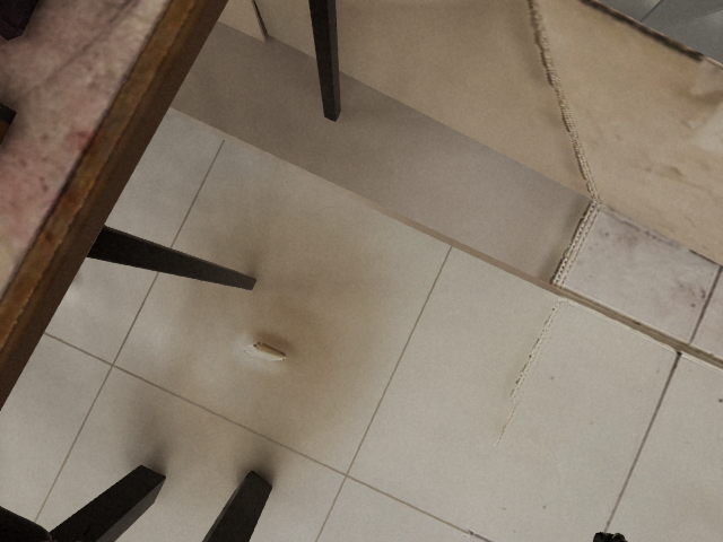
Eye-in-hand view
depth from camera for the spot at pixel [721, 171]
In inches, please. 23.3 in, roughly.
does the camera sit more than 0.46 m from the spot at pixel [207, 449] Yes
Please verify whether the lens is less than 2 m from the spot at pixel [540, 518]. Yes
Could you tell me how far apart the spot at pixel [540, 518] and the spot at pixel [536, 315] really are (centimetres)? It comes to 31.3 cm.
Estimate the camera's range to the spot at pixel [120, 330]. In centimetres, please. Maybe 90.7 cm.
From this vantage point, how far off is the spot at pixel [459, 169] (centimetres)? Roughly 87.4 cm from the viewpoint.
